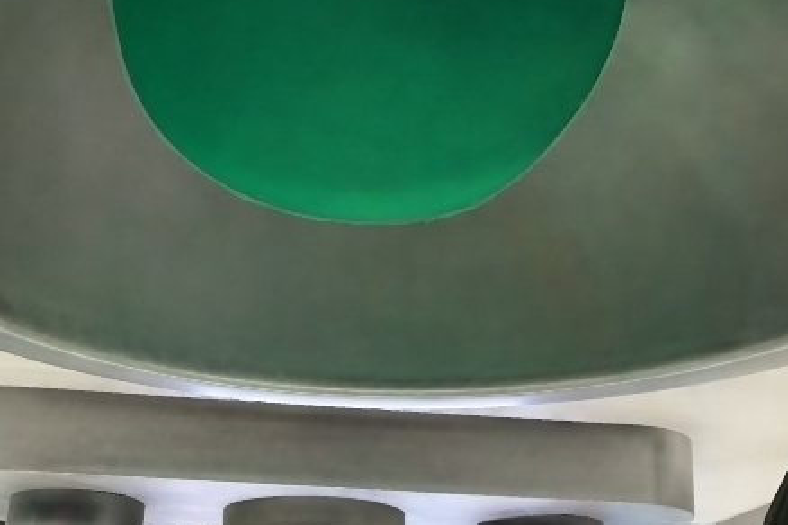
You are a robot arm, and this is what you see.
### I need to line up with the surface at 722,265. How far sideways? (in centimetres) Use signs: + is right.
6.3

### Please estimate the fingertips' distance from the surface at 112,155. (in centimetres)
8.9

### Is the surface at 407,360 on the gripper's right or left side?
right

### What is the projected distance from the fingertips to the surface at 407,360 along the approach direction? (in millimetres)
60

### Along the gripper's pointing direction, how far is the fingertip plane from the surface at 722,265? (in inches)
2.2

